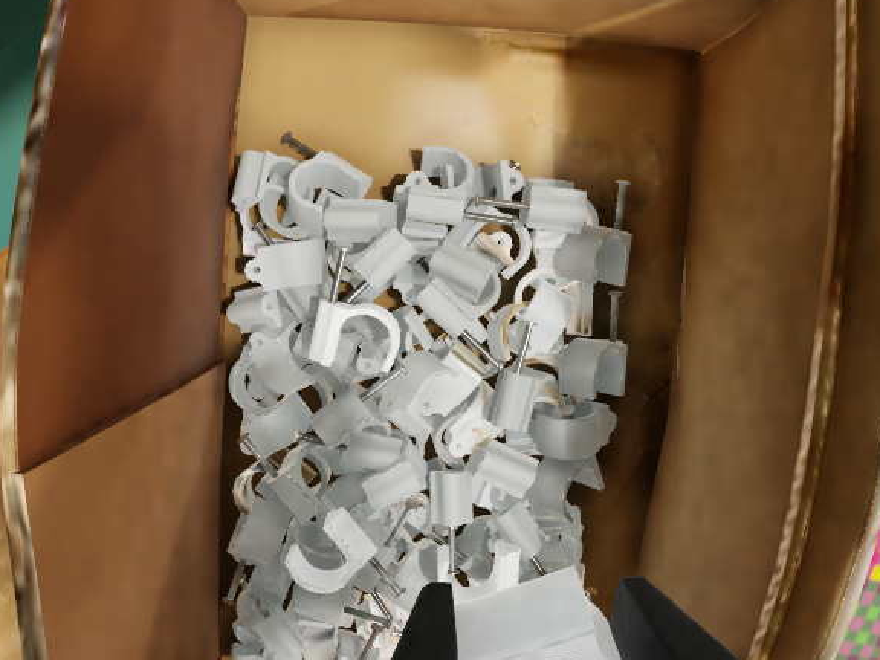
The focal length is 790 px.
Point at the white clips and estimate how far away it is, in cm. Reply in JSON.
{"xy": [523, 512], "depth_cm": 22.4}
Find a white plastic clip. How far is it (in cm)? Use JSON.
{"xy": [342, 532], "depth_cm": 20.8}
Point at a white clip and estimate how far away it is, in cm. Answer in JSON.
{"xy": [500, 617], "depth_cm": 8.2}
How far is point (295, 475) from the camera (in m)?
0.217
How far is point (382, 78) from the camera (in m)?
0.232
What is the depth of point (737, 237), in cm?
18.7
